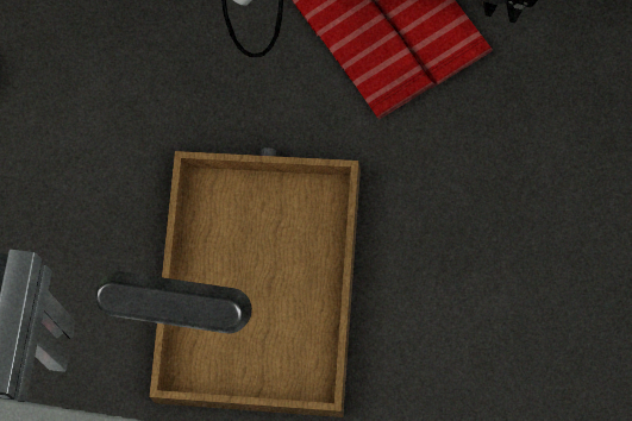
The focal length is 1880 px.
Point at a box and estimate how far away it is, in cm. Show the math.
Pixel: (233, 234)
Opposite edges: (246, 410), (265, 147)
Apparent span = sqrt((265 - 246)^2 + (410 - 147)^2) = 264 px
True span ≈ 30.4 cm
Distance = focal length * true span / apparent span = 1880 * 30.4 / 264 = 216.5 cm
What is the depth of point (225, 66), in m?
2.246
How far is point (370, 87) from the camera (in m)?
2.201
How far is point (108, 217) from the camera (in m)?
2.203
